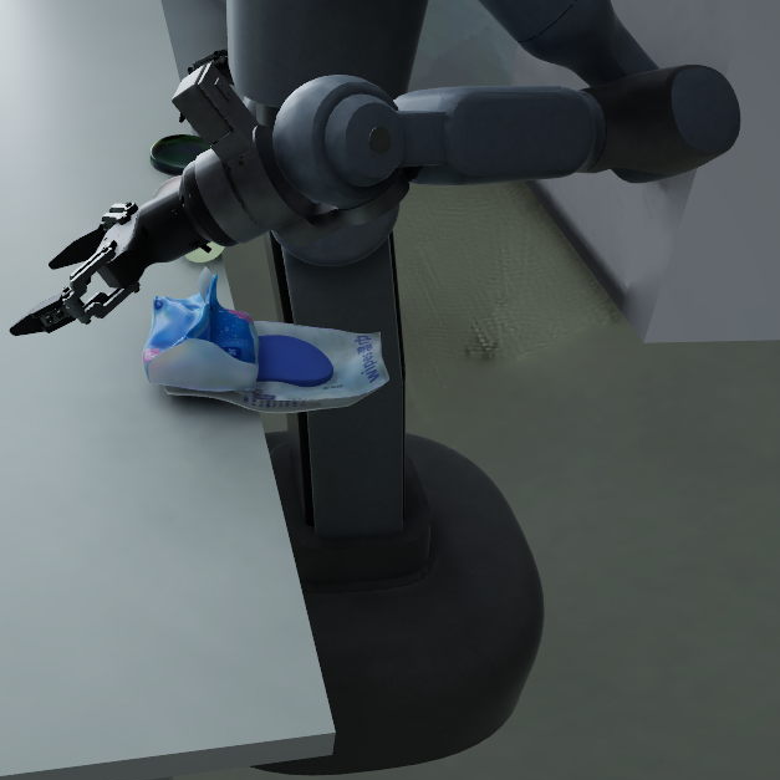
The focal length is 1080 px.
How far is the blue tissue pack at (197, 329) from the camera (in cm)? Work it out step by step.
Actual size ≈ 10.4 cm
Endpoints: (150, 329), (255, 329)
Size in the image = 255 − 150 = 105 px
Distance = focal length × actual size / size in the image = 1080 × 10.4 / 105 = 107.0 cm
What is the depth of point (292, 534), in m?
1.449
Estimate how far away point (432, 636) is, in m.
1.442
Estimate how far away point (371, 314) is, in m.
1.250
